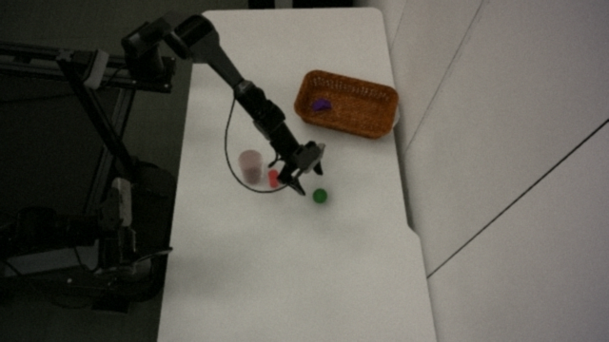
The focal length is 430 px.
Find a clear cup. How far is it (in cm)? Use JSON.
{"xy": [251, 161], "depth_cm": 122.8}
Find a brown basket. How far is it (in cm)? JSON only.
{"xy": [389, 105], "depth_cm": 133.1}
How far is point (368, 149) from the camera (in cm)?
129.7
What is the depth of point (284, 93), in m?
1.39
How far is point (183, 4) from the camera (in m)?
2.62
